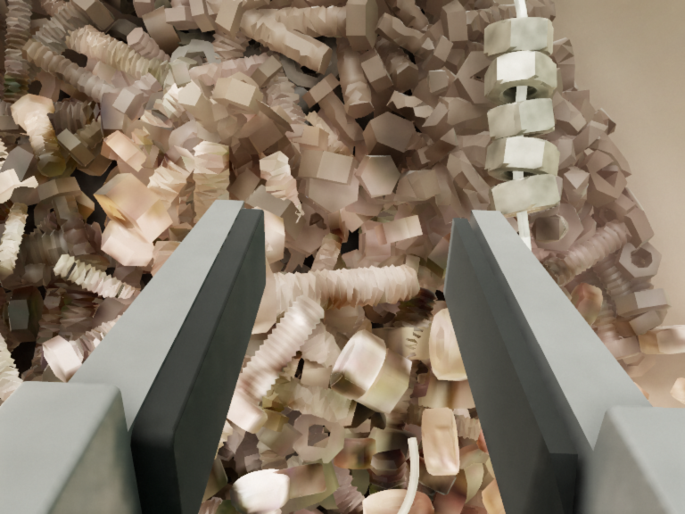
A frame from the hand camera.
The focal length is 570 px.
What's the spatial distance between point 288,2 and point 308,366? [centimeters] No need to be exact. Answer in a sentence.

The segment joining point 288,2 and point 308,366 has a length of 10 cm.

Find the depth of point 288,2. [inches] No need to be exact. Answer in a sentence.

Relative to the camera, point 288,2 sits at a depth of 6 in.

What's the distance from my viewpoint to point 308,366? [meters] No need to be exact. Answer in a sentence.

The depth of point 308,366 is 0.14 m.

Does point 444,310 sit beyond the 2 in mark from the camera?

Yes

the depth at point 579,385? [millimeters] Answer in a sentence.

Point 579,385 has a depth from the camera of 46 mm.

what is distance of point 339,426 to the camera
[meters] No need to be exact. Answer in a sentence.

Relative to the camera, point 339,426 sits at a depth of 0.14 m.

